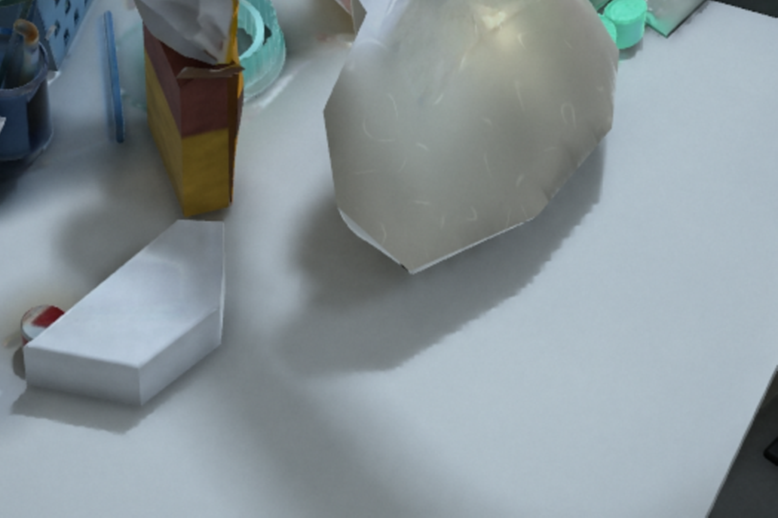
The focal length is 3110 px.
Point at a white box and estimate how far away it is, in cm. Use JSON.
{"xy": [156, 309], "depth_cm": 184.5}
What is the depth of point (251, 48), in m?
1.997
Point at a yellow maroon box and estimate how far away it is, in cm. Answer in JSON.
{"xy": [177, 23], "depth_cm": 182.5}
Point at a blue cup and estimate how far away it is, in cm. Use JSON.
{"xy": [0, 69], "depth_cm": 193.7}
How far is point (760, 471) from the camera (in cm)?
247.3
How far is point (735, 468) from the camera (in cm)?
247.7
